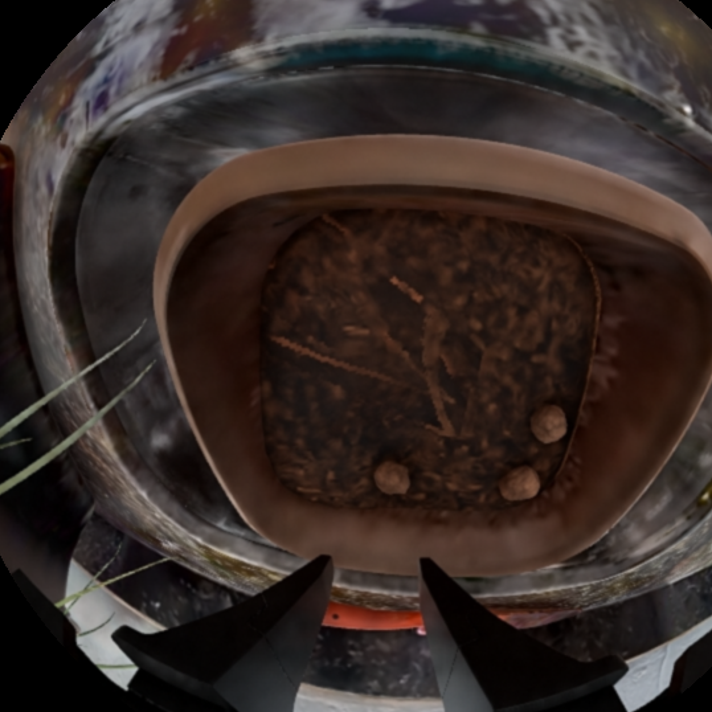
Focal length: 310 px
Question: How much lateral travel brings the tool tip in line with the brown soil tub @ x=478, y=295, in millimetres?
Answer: 46 mm to the right.

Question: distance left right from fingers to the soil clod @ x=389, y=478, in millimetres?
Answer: 4 mm to the right.

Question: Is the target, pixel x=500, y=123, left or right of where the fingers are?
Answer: Right.

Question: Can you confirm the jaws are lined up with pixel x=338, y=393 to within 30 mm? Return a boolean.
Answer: False

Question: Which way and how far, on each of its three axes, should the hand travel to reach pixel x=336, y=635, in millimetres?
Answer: 53 mm to the left / 221 mm down / 97 mm forward.

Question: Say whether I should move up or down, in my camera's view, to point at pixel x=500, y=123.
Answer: Up.

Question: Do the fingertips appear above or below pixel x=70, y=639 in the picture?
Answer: Above.

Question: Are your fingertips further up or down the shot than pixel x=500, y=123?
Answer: Down.

